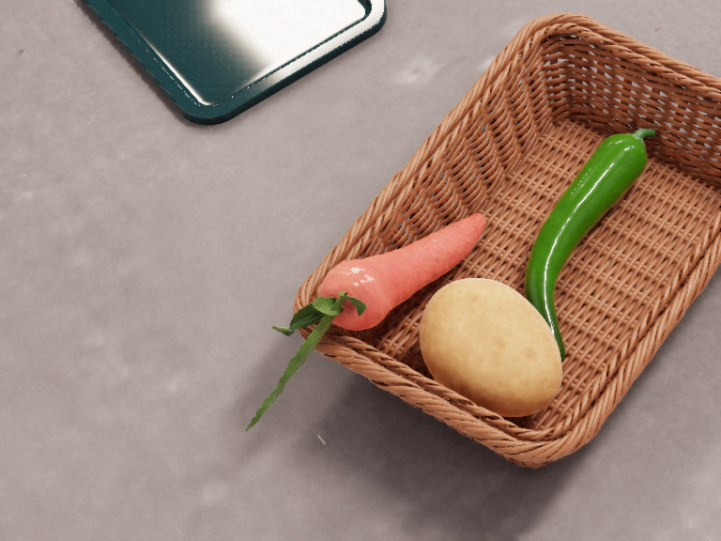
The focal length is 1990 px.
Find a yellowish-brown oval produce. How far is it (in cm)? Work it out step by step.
Location: (483, 366)
Edges: (426, 307), (560, 385)
Apparent size = sqrt((560 - 426)**2 + (385 - 307)**2) = 155 px
Physical size ~ 9.0 cm
Depth = focal length * physical size / apparent size = 1990 * 9.0 / 155 = 115.5 cm
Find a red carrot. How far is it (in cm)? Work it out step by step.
Location: (398, 275)
Edges: (326, 275), (368, 328)
Apparent size = sqrt((368 - 326)**2 + (328 - 275)**2) = 68 px
Physical size ~ 3.9 cm
Depth = focal length * physical size / apparent size = 1990 * 3.9 / 68 = 114.1 cm
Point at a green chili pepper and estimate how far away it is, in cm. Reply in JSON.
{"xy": [557, 236], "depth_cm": 120.6}
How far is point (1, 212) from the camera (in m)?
1.297
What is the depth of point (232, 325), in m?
1.233
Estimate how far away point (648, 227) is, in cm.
123.4
